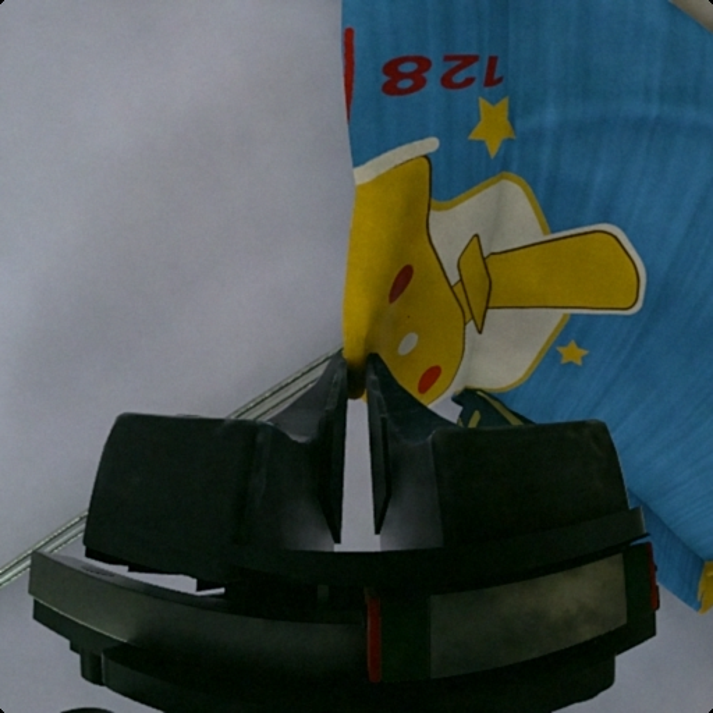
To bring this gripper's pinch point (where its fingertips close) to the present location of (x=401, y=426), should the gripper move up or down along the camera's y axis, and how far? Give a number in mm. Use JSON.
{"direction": "down", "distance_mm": 17}

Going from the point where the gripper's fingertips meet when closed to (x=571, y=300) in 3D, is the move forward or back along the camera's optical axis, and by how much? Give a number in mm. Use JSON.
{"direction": "forward", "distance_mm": 27}

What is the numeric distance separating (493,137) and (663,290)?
11.7cm

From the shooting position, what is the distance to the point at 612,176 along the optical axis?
105 millimetres

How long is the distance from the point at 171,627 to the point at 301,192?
1.035ft

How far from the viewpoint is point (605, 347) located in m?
0.171

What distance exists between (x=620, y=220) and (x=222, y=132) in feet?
0.869

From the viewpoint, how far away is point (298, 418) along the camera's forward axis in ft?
0.254

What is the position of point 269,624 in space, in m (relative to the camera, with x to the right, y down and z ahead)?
(-0.008, 0.026, 0.025)

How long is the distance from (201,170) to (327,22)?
16.6 centimetres

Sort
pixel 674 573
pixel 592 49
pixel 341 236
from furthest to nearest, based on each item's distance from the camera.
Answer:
pixel 341 236, pixel 674 573, pixel 592 49

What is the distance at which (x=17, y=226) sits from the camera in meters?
0.145

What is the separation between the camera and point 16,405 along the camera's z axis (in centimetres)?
20.1

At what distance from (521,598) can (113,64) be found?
0.295 m

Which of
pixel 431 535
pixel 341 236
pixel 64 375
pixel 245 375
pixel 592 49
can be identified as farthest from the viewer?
pixel 245 375

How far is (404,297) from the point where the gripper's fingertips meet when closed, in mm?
38

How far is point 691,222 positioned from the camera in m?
0.095

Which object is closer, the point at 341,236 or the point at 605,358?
the point at 605,358

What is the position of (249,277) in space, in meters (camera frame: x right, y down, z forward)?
(-0.099, -0.073, 0.304)

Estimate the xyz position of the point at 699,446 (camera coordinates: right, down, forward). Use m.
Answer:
(0.212, 0.055, 0.132)

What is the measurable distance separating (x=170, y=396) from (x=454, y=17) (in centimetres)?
36.5

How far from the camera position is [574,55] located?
0.078 m

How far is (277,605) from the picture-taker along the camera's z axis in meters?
0.084

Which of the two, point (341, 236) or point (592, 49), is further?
point (341, 236)

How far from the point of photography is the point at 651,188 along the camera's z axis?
0.323 feet

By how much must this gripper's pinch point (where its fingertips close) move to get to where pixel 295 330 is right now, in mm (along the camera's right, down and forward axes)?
(-67, -26, 239)

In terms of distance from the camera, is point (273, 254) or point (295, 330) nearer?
point (273, 254)
